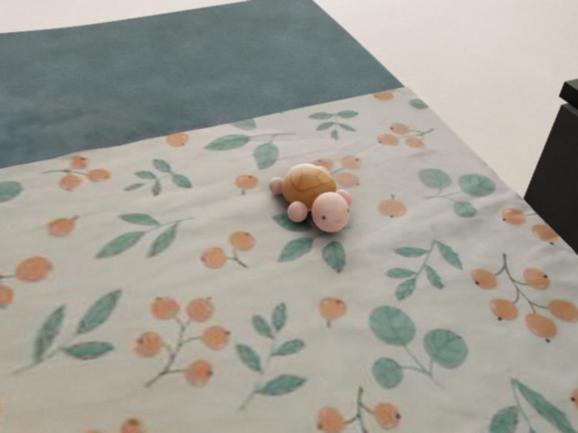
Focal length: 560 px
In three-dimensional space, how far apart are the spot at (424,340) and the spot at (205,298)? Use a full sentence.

Between the spot at (424,340) and the spot at (205,298), the distance is 15.9 cm.

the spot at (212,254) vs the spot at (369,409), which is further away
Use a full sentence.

Looking at the spot at (212,254) and the spot at (369,409), the one further back is the spot at (212,254).

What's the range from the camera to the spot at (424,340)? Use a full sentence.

From where the picture was taken, the spot at (424,340) is about 38.7 cm away.

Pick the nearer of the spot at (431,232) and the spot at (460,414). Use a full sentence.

Of the spot at (431,232) and the spot at (460,414), nearest the camera position is the spot at (460,414).

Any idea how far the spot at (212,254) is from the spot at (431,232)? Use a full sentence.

As the crow flies, the spot at (212,254) to the spot at (431,232) is 18.2 cm.

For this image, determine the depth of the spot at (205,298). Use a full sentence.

The estimated depth of the spot at (205,298) from the camera is 41.0 cm.

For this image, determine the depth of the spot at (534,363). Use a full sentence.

Measured from the camera, the spot at (534,363) is 37.6 cm away.

